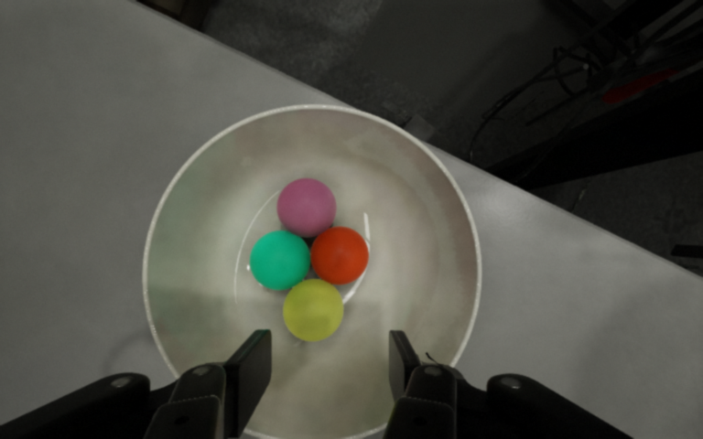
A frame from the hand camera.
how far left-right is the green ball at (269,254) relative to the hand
About 41 mm left, I think.
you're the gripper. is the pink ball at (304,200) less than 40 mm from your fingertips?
no
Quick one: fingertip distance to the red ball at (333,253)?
That's about 65 mm.
